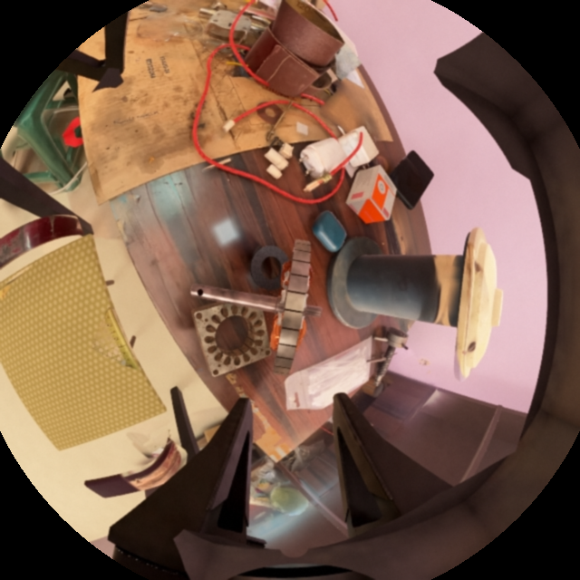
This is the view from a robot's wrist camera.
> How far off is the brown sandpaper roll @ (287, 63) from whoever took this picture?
0.174 m
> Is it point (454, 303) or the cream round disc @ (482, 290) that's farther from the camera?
point (454, 303)
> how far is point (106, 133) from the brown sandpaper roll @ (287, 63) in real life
0.227 m
